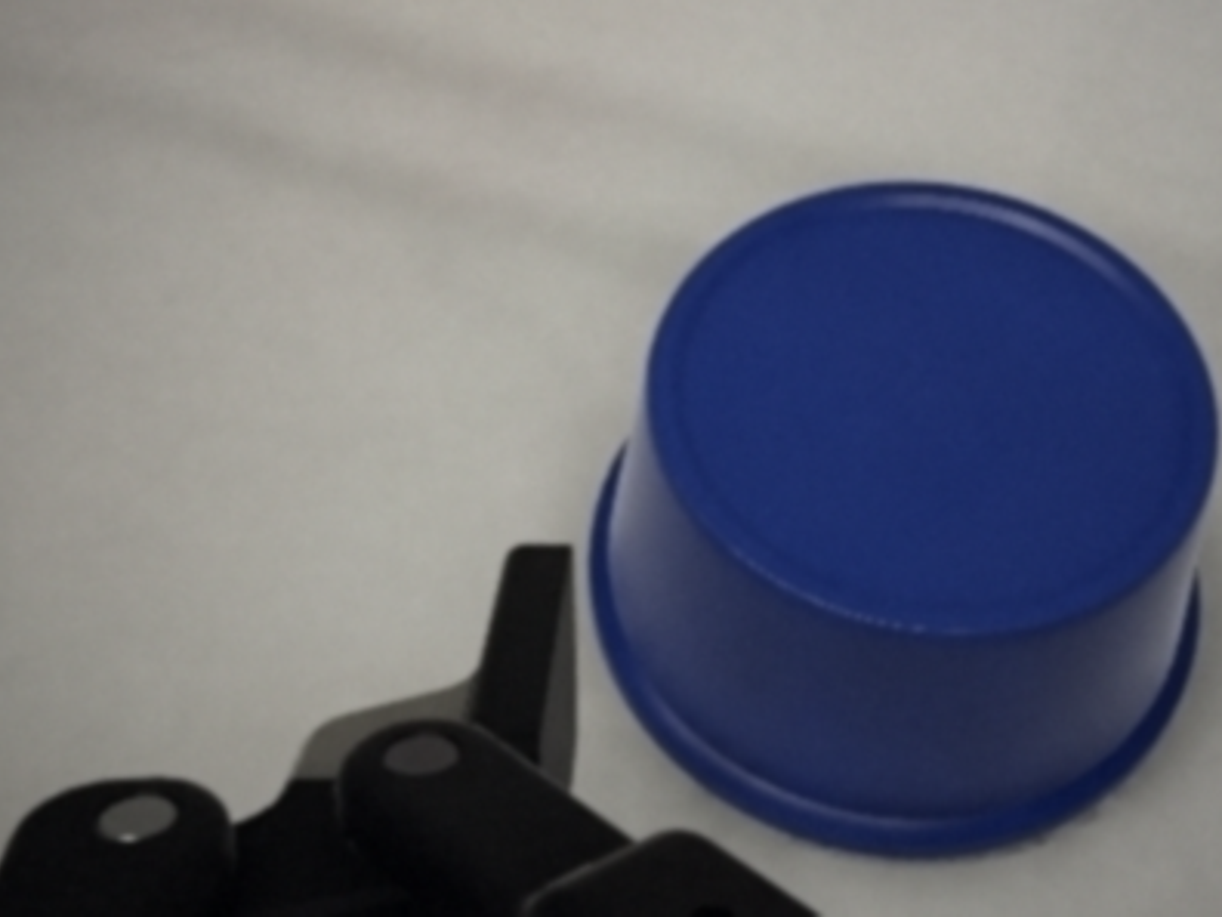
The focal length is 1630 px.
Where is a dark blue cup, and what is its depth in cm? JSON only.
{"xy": [970, 597], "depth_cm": 16.1}
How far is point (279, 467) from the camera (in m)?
0.220
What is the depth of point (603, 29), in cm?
27.1
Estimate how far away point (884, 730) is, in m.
0.171
